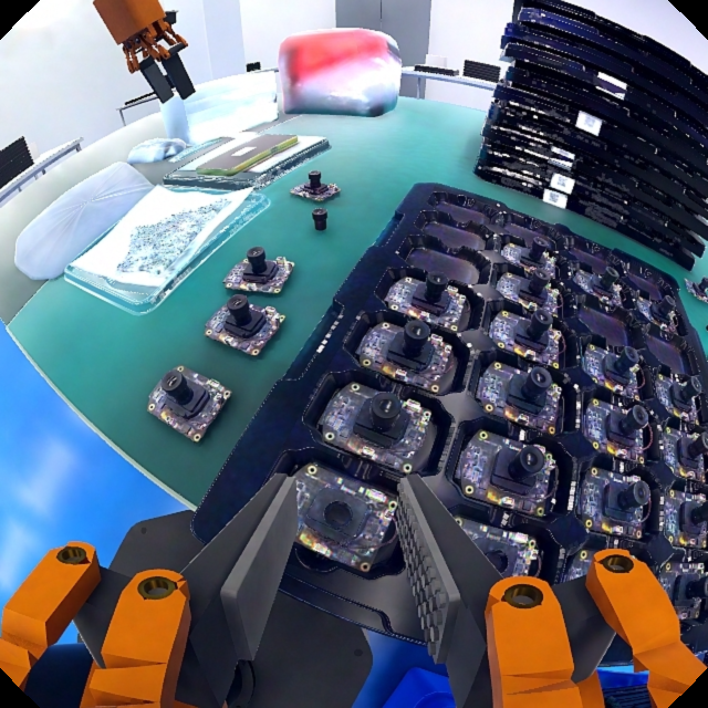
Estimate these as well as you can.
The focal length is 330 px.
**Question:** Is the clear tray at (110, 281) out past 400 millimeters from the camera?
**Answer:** nope

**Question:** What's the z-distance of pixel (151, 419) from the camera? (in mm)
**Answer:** 180

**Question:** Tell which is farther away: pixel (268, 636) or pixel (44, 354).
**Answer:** pixel (268, 636)

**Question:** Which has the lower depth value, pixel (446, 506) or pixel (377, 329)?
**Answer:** pixel (446, 506)

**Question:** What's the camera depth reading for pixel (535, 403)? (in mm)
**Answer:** 171

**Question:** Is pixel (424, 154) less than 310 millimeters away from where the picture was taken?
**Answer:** nope

